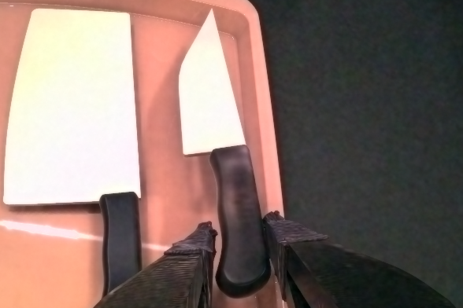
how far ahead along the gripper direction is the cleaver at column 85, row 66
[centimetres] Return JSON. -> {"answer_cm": 8.1}
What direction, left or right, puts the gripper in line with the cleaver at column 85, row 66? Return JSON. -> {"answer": "left"}
